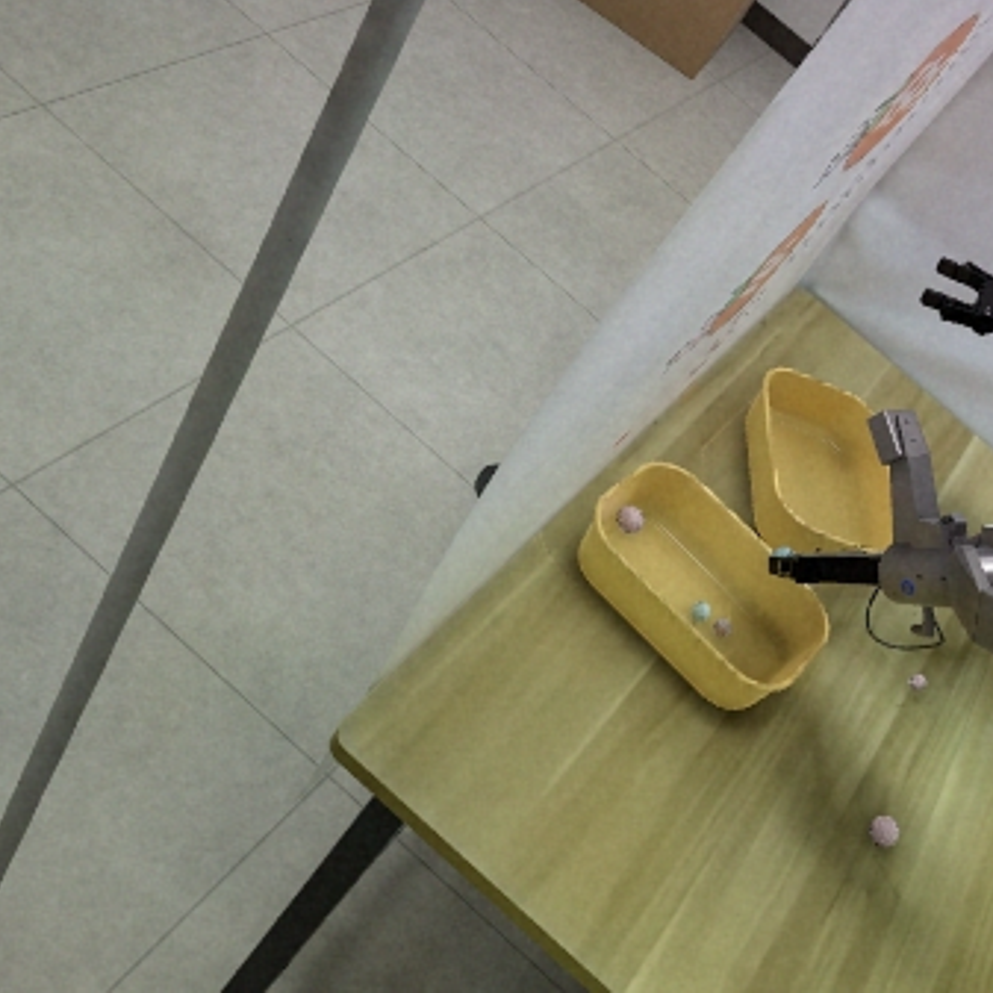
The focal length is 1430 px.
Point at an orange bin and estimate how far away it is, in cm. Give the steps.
Pixel: (685, 534)
Edge pixels: (606, 492), (795, 680)
Size in pixels = sqrt((795 - 606)^2 + (680 - 492)^2) = 267 px
Physical size: about 25.0 cm
Depth = focal length * physical size / size in pixels = 1430 * 25.0 / 267 = 133.9 cm
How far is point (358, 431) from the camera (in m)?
2.38
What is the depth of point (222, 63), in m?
2.85
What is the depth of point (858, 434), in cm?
169.6
